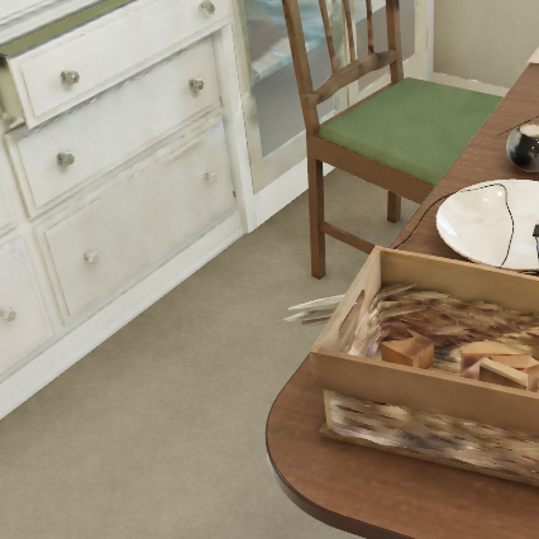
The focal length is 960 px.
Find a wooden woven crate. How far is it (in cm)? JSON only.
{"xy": [505, 433], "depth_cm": 92.7}
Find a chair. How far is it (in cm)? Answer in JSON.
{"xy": [428, 120], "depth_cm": 230.1}
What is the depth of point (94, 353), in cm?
236.5
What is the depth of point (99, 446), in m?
2.117
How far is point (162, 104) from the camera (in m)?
2.323
